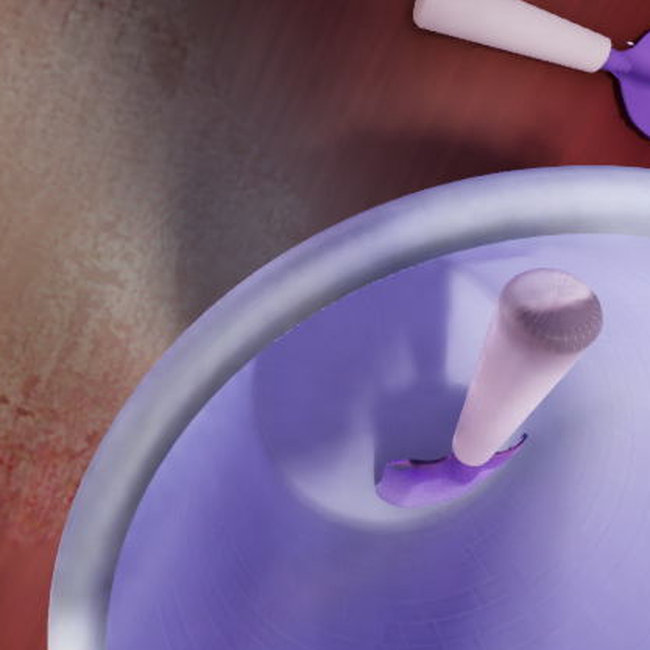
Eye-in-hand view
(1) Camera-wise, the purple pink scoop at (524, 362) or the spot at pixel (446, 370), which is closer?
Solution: The purple pink scoop at (524, 362).
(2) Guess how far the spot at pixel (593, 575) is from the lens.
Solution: 20.2cm.
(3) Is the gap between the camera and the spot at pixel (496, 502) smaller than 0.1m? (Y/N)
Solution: N.
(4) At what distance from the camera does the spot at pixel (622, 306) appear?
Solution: 16.7cm.
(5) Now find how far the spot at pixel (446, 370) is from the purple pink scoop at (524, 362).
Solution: 15.9cm.
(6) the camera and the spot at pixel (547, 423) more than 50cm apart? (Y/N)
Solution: N.
